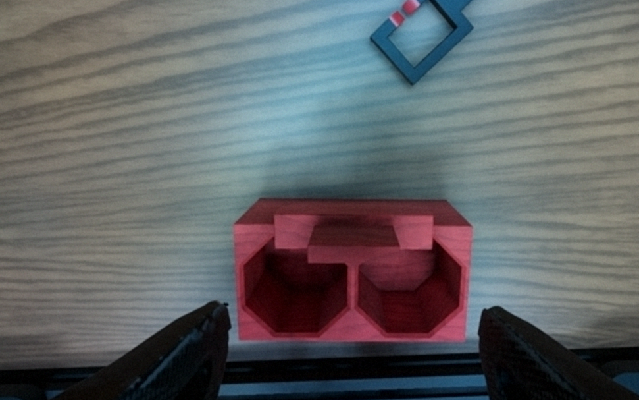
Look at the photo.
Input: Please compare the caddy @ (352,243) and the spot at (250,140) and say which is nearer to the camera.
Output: caddy @ (352,243)
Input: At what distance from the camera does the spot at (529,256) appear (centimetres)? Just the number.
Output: 21.3
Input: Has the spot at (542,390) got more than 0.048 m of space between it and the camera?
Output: yep
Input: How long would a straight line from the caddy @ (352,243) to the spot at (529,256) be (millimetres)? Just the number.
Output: 138
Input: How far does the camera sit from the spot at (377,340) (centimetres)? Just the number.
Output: 17.9
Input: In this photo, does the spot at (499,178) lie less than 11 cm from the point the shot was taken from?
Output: nope
